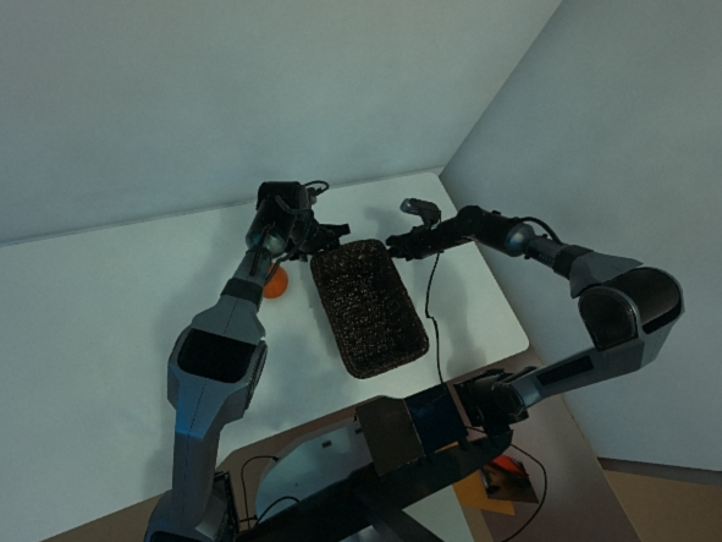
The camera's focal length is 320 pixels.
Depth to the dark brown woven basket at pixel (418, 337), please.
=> 72.0 centimetres.
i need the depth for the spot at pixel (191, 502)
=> 35.9 centimetres.
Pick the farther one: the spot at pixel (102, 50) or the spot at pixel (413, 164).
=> The spot at pixel (413, 164).
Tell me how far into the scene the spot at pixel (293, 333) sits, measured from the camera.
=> 73.9 centimetres.
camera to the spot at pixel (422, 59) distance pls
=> 68.0 centimetres.
